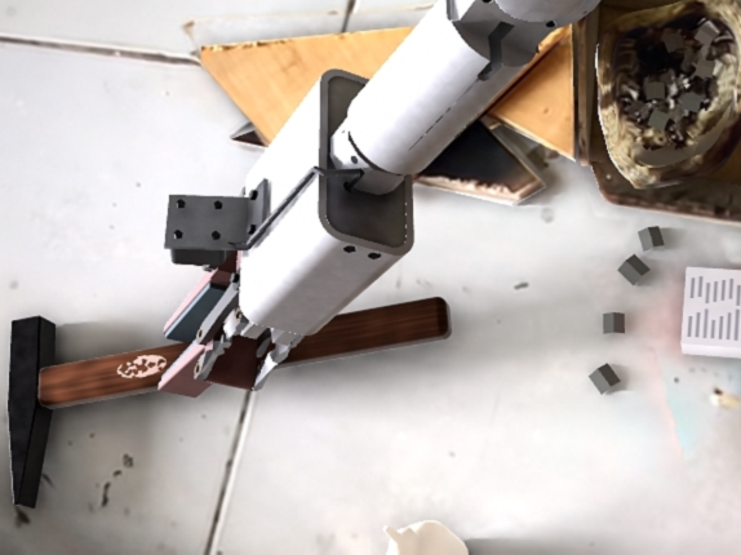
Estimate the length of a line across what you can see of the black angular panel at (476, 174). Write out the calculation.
True size ≈ 4.5 cm
Endpoints: (451, 147), (506, 205)
Apparent size = √((506 − 451)² + (205 − 147)²) = 80 px
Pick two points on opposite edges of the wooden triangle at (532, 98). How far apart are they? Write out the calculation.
True size ≈ 3.9 cm
Endpoints: (501, 99), (573, 97)
Apparent size = √((573 − 501)² + (99 − 97)²) = 72 px
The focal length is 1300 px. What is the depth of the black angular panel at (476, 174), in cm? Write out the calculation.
Depth = focal length × true size / apparent size = 1300 × 4.5 / 80 = 73.1 cm
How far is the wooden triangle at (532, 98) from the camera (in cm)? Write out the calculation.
Depth = focal length × true size / apparent size = 1300 × 3.9 / 72 = 70.4 cm
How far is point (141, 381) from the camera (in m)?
0.672
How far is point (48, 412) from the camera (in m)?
0.690
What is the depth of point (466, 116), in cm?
49.1
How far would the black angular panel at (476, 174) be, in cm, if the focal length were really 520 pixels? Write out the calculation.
Depth = focal length × true size / apparent size = 520 × 4.5 / 80 = 29.2 cm
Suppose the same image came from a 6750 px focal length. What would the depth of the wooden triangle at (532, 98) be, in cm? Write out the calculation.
Depth = focal length × true size / apparent size = 6750 × 3.9 / 72 = 365.6 cm
